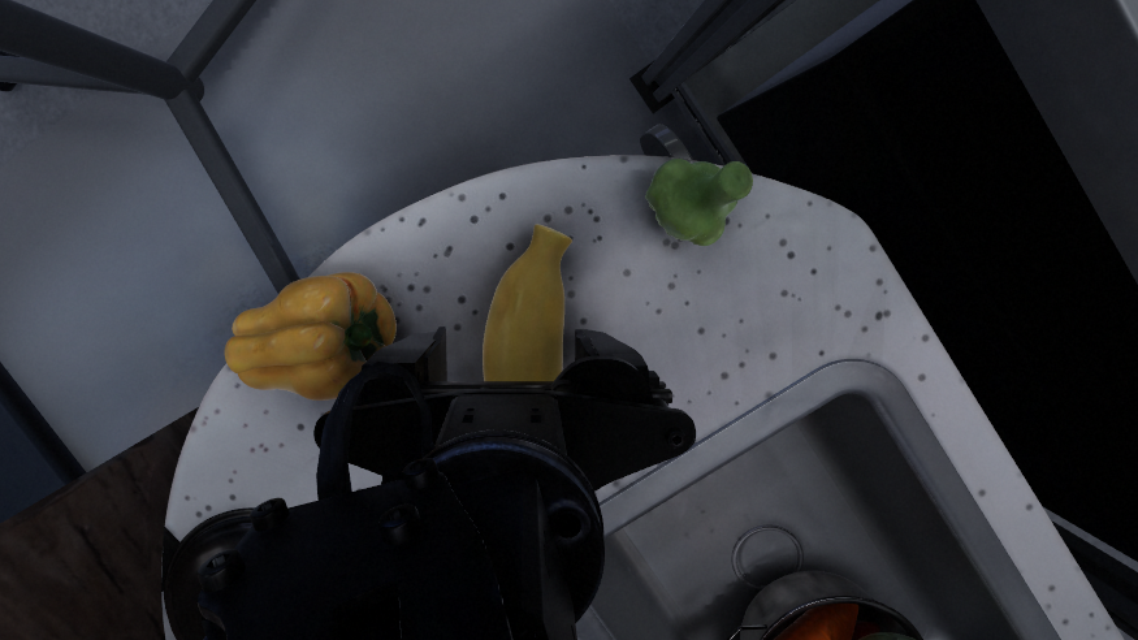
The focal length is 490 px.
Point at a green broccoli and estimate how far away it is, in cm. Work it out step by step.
Position in the image: (680, 200)
Edges: (658, 168), (729, 214)
Apparent size = sqrt((729 - 658)^2 + (214 - 168)^2) = 85 px
Physical size: about 3.4 cm
Distance from the camera = focal length * physical size / apparent size = 490 * 3.4 / 85 = 19.6 cm
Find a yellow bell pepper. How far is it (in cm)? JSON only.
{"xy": [316, 337], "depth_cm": 17.0}
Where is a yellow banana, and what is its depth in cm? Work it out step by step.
Position in the image: (513, 355)
Edges: (491, 301), (564, 306)
Apparent size = sqrt((564 - 491)^2 + (306 - 301)^2) = 73 px
Physical size: about 2.9 cm
Distance from the camera = focal length * physical size / apparent size = 490 * 2.9 / 73 = 19.5 cm
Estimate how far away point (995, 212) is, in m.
0.34
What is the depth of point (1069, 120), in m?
0.20
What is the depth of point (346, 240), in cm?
77.6
